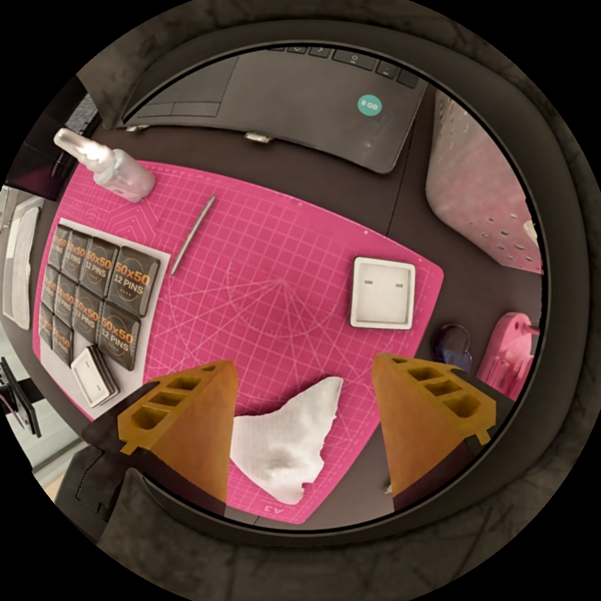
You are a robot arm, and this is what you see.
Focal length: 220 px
Q1. From this vantage point, how far off is the printed badge near column 77, row 255?
(a) 57.9 cm
(b) 28.5 cm
(c) 117.7 cm
(d) 14.0 cm
A1. d

Q2. From this vantage point, how far off is the shallow square white tray near column 370, row 283?
(a) 22.4 cm
(b) 15.1 cm
(c) 33.2 cm
(d) 49.1 cm
A2. b

Q3. From this vantage point, how far off is the tile near column 64, row 348?
(a) 43.3 cm
(b) 14.0 cm
(c) 29.7 cm
(d) 20.4 cm
A3. b

Q4. From this vantage point, how far off is the bottle nozzle near column 103, row 156?
(a) 26.5 cm
(b) 4.8 cm
(c) 15.0 cm
(d) 8.5 cm
A4. d

Q5. From this vantage point, how far off is the glue bottle near column 137, row 179?
(a) 6.9 cm
(b) 12.5 cm
(c) 2.1 cm
(d) 3.8 cm
A5. b

Q6. From this vantage point, how far off is the surface at column 334, row 301?
(a) 8.0 cm
(b) 56.4 cm
(c) 15.3 cm
(d) 29.4 cm
A6. c

Q7. Say the depth of the white cloth near column 291, row 462.
(a) 13.6 cm
(b) 22.4 cm
A7. a

